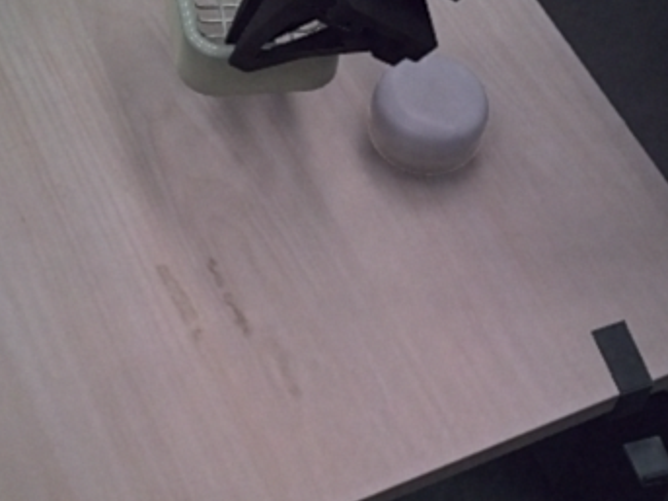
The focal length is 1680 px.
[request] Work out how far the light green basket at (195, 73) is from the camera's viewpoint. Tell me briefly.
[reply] It's about 874 mm away.
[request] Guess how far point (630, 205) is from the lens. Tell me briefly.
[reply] Close to 938 mm.
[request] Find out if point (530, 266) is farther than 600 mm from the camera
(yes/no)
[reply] Yes
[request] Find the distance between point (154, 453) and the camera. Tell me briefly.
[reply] 824 mm, roughly.
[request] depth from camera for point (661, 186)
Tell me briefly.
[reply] Depth: 948 mm.
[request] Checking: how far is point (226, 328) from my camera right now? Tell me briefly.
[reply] The camera is 869 mm from point (226, 328).
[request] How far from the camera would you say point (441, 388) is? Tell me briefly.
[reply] Its depth is about 860 mm.
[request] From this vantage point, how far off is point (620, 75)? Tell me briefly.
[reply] Roughly 1492 mm from the viewpoint.
